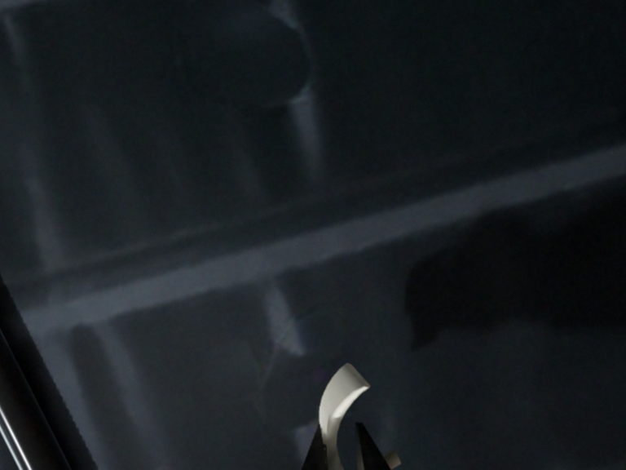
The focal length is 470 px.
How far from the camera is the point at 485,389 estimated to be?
19.1cm

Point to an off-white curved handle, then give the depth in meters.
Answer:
(341, 391), 0.119 meters

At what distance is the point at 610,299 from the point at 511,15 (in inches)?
4.73

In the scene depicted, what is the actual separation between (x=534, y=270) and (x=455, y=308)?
35mm

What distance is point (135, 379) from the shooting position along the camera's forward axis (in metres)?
0.190

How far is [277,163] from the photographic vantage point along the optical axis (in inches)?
7.48

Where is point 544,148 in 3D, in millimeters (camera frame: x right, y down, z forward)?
(93, -34, 190)

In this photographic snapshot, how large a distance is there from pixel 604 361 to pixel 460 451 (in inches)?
2.70

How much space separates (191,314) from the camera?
190 millimetres

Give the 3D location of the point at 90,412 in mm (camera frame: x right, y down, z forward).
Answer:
(-89, 71, 190)

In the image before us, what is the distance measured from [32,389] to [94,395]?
0.083ft

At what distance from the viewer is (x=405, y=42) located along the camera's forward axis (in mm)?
190

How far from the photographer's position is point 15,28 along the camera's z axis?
0.622 feet

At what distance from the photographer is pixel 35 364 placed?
0.624 feet

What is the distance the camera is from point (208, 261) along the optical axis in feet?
0.624
